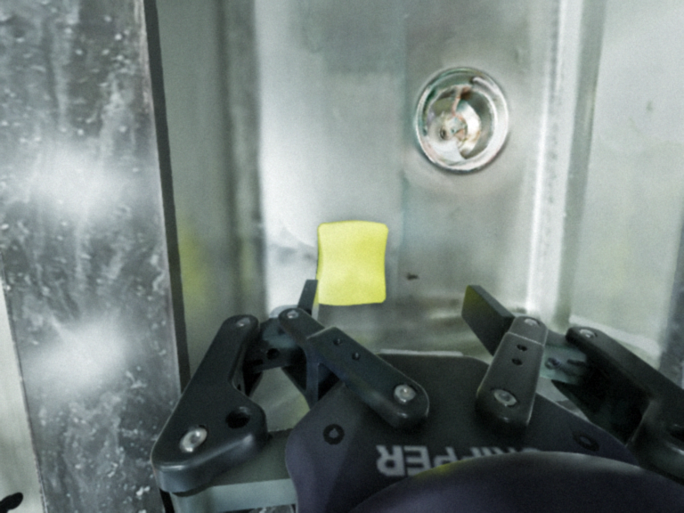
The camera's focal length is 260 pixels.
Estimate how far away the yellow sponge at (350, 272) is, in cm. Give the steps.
True span ~ 9.2 cm
Edges: (349, 304), (353, 219)
Span in the image = sqrt((353 - 349)**2 + (304 - 219)**2) = 85 px
Distance = focal length * true span / span in the image = 260 * 9.2 / 85 = 28.1 cm
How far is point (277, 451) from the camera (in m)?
0.065
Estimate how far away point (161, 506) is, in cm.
17.4
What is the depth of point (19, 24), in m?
0.132
